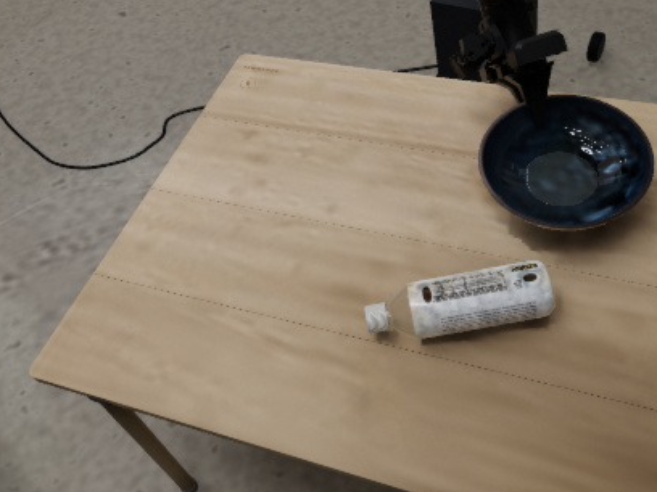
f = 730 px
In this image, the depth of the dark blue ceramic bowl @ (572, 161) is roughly 89.8 cm.
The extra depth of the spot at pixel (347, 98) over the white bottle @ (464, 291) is 31.7 cm.
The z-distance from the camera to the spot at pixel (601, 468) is 71.3 cm.
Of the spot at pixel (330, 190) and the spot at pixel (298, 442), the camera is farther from the spot at pixel (330, 190).
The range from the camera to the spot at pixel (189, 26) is 209.2 cm.
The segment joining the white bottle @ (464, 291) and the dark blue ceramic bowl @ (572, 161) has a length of 24.6 cm.
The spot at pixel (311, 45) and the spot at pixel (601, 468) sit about 146.6 cm from each other.
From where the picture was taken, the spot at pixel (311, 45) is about 193.3 cm away.
